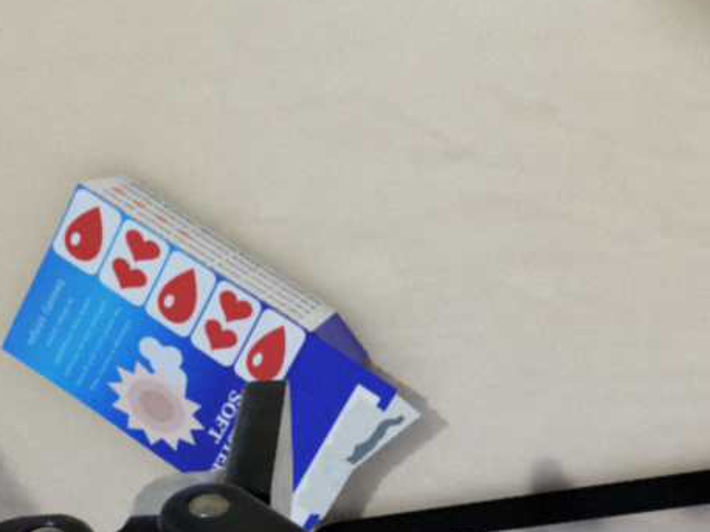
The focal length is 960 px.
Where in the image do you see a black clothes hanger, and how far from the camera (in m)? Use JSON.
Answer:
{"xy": [419, 521], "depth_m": 0.357}

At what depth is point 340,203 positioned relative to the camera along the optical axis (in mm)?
350

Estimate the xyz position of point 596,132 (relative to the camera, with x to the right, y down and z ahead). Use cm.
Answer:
(7.9, -4.3, 32.3)

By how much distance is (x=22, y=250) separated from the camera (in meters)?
0.388

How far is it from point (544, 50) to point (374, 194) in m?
0.075

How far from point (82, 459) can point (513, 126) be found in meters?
0.223

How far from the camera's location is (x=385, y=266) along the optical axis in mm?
350

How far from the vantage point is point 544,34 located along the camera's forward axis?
322 millimetres

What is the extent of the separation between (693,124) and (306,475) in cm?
17.5

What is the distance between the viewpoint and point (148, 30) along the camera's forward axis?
0.357 m

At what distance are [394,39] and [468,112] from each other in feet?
0.115

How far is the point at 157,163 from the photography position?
366mm

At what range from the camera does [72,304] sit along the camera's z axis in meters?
0.347

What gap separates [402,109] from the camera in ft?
1.109

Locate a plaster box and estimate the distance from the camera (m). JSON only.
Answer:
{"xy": [179, 337], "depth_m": 0.339}

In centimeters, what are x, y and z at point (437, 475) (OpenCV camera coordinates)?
(3.2, 8.0, 35.9)

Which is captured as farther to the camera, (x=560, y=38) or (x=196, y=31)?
(x=196, y=31)
